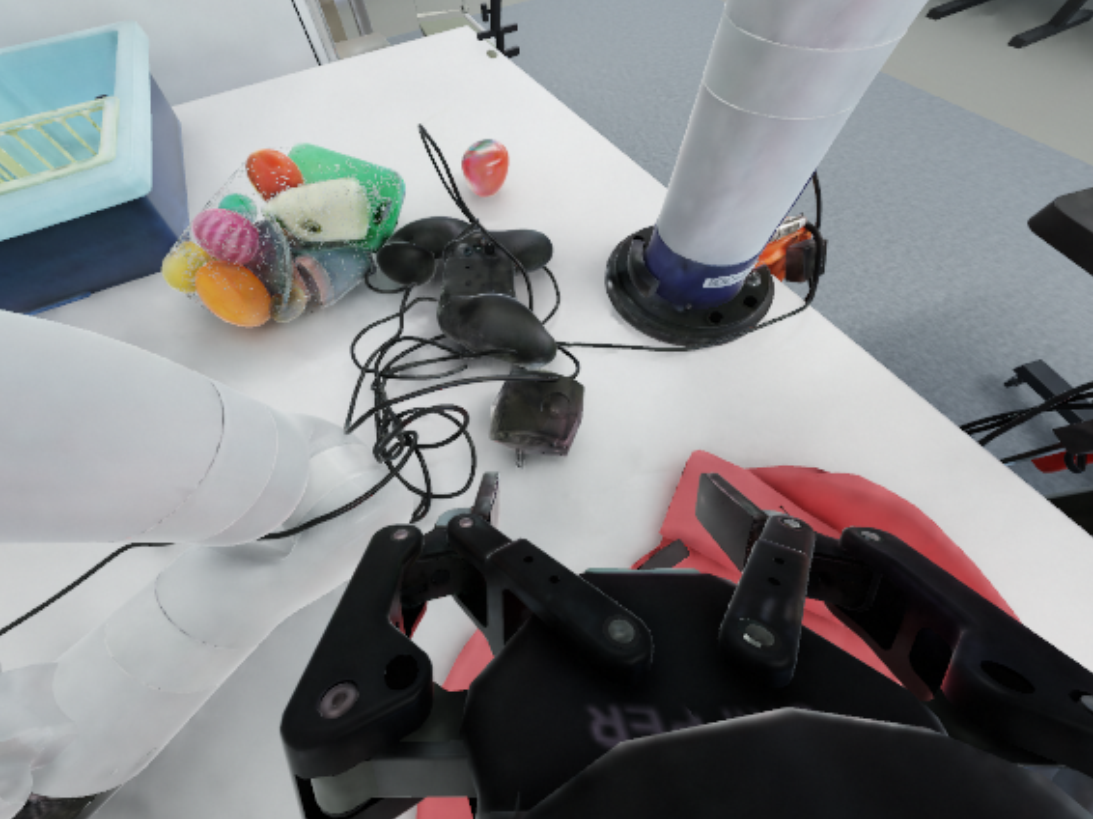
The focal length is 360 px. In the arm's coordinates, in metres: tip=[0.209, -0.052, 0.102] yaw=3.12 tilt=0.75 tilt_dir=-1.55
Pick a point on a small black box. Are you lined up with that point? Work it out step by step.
Small black box: at (547, 431)
Where the gripper would land if lowered vertically: (573, 522)
Offset right in the picture ≈ -0.020 m
Offset up in the picture ≈ 0.052 m
Picture right, in the arm's axes = (cos(yaw), sin(yaw)) = (cos(3.12), sin(3.12)) = (-1.000, 0.022)
Picture up, in the arm's axes = (-sin(yaw), cos(yaw)) = (-0.022, -1.000)
Move = offset right × picture right + offset up × picture up = -0.020 × (-1.000, 0.022) + 0.052 × (-0.022, -1.000) = (0.019, -0.052) m
Goal = tip + move = (0.209, -0.052) + (0.019, -0.052) = (0.228, -0.104) m
Distance to move = √(0.019² + (-0.052)²) = 0.055 m
Lined up (within 0.02 m)? 0.055 ≥ 0.02, so no
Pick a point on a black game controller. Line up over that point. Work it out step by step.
Black game controller: at (493, 317)
Where the gripper would land if lowered vertically: (573, 522)
Offset right in the picture ≈ -0.062 m
Offset up in the picture ≈ 0.153 m
Picture right, in the arm's axes = (cos(yaw), sin(yaw)) = (cos(3.12), sin(3.12)) = (-1.000, 0.022)
Picture up, in the arm's axes = (-sin(yaw), cos(yaw)) = (-0.022, -1.000)
Move = offset right × picture right + offset up × picture up = -0.062 × (-1.000, 0.022) + 0.153 × (-0.022, -1.000) = (0.059, -0.154) m
Goal = tip + move = (0.209, -0.052) + (0.059, -0.154) = (0.268, -0.206) m
Distance to move = √(0.059² + (-0.154)²) = 0.165 m
Already lined up (within 0.02 m)? 0.165 ≥ 0.02, so no
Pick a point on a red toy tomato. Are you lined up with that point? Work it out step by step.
Red toy tomato: at (481, 174)
Where the gripper would land if lowered vertically: (573, 522)
Offset right in the picture ≈ -0.089 m
Offset up in the picture ≈ 0.386 m
Picture right, in the arm's axes = (cos(yaw), sin(yaw)) = (cos(3.12), sin(3.12)) = (-1.000, 0.022)
Picture up, in the arm's axes = (-sin(yaw), cos(yaw)) = (-0.022, -1.000)
Move = offset right × picture right + offset up × picture up = -0.089 × (-1.000, 0.022) + 0.386 × (-0.022, -1.000) = (0.081, -0.388) m
Goal = tip + move = (0.209, -0.052) + (0.081, -0.388) = (0.290, -0.440) m
Distance to move = √(0.081² + (-0.388)²) = 0.396 m
Lined up (within 0.02 m)? 0.396 ≥ 0.02, so no
